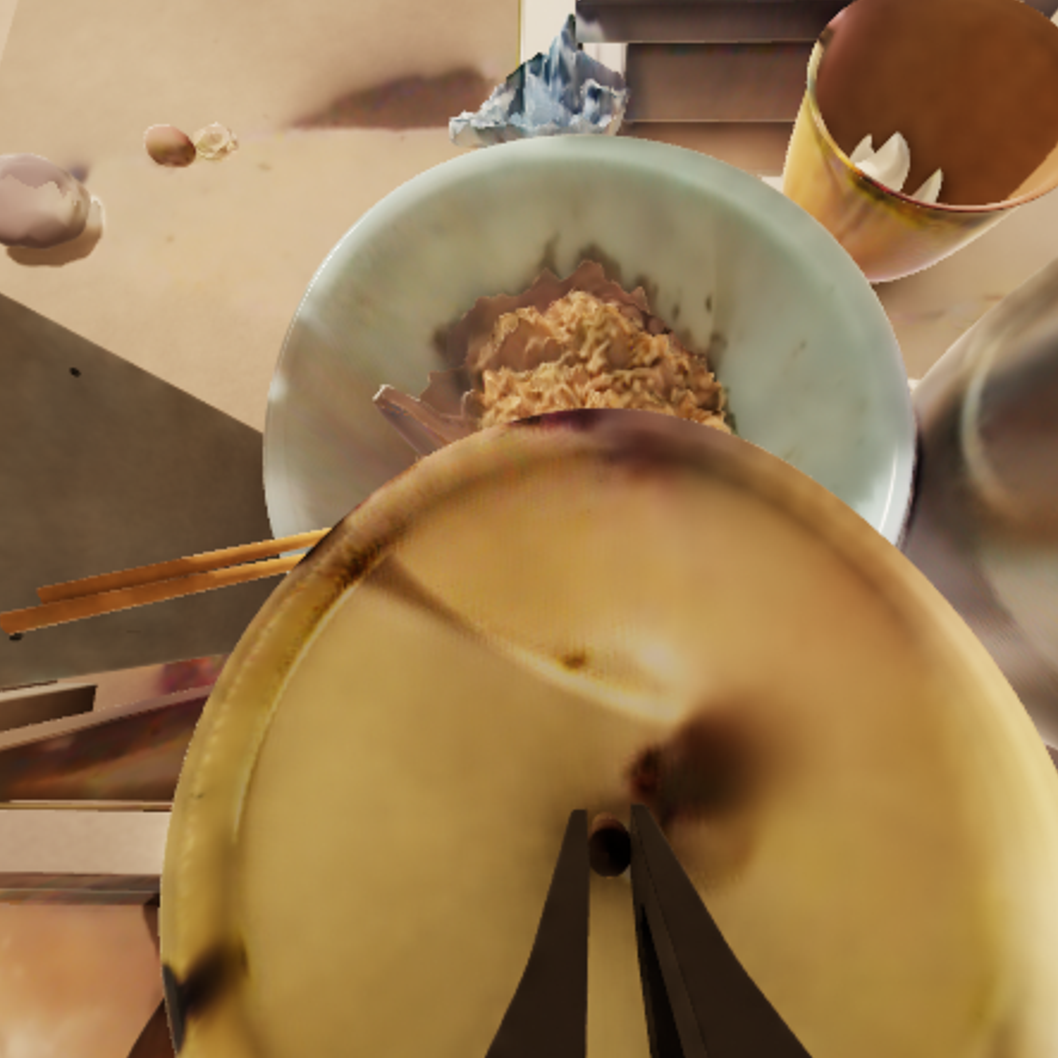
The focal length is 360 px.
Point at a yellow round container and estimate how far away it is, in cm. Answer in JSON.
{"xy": [989, 48], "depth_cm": 28.8}
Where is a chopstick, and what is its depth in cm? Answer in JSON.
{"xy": [132, 581], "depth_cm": 14.3}
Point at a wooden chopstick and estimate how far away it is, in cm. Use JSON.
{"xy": [94, 605], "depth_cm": 13.3}
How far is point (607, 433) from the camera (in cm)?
10.0
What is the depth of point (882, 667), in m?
0.095
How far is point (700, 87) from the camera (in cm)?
34.2
